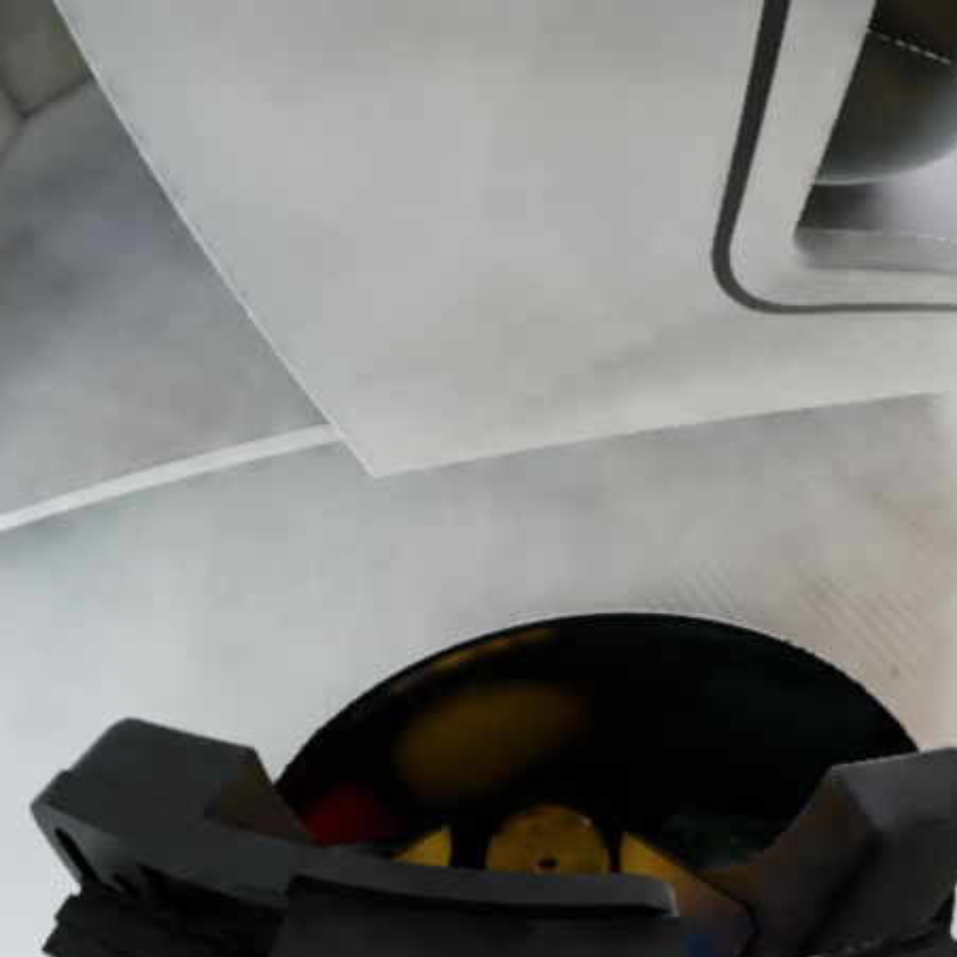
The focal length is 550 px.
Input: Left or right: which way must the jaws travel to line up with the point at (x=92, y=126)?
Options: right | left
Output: left
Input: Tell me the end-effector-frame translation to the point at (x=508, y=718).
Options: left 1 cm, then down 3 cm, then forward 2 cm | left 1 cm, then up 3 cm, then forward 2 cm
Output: left 1 cm, then up 3 cm, then forward 2 cm
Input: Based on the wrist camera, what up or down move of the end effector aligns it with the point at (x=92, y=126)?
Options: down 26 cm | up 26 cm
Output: up 26 cm
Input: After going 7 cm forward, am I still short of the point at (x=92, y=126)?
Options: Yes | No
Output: Yes
